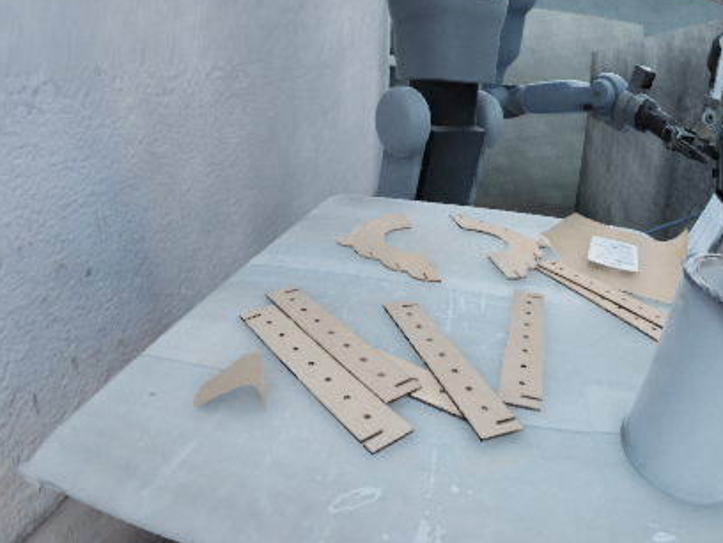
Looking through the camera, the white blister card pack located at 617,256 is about 22.6 inches away.
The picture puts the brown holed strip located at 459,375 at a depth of 13.5 inches.
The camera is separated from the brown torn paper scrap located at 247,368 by 12.2 inches.
